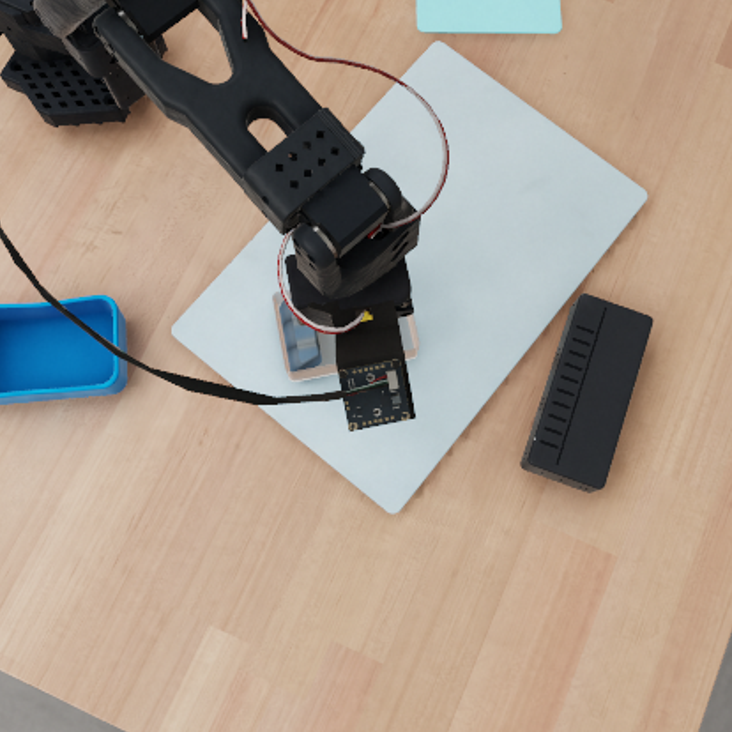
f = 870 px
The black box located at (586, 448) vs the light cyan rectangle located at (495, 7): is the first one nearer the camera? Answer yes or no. Yes
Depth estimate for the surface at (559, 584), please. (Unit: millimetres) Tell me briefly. Roughly 555 millimetres from the viewpoint.
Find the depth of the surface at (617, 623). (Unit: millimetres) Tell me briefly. About 549 millimetres.
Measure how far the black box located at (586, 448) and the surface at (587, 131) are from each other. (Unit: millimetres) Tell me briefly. I get 241 millimetres.
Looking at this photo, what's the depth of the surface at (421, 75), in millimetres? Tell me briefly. 633 millimetres or so.
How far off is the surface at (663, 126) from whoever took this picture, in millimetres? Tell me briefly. Roughly 630 millimetres from the viewpoint.
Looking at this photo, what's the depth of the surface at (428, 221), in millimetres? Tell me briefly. The depth is 606 millimetres.
